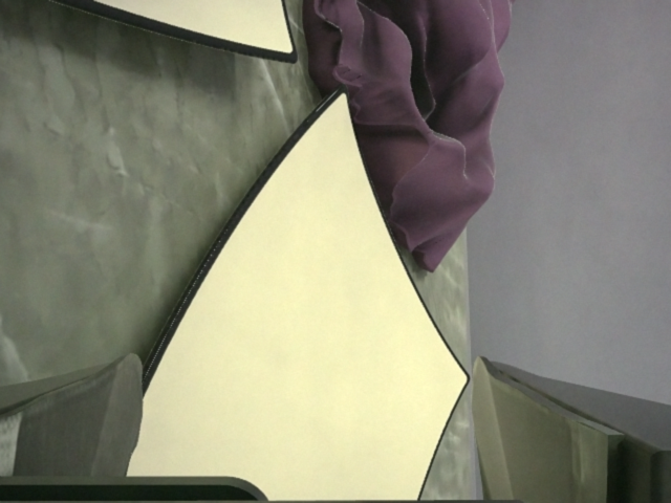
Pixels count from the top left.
**Verify: point (669, 431) has smaller depth from the camera than point (635, 115).**
Yep.

**Distance of point (542, 387) from the lens? Measure in centimetres.**
12.0 centimeters.

**What's the depth to point (41, 94)? Measure in centimetres.**
24.3 centimeters.

**Give me the range from the camera to point (432, 274). Measure in centimetres.**
51.2 centimeters.

